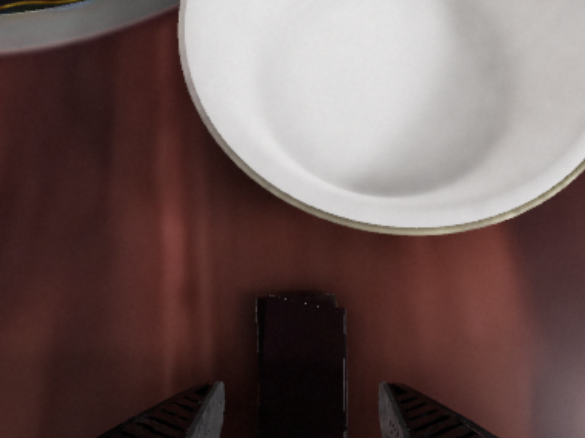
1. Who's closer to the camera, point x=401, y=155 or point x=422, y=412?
point x=422, y=412
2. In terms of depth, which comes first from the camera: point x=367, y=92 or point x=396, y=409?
point x=396, y=409
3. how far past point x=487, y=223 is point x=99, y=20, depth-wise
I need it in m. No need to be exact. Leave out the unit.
0.06
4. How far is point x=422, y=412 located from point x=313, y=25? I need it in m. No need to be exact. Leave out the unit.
0.12
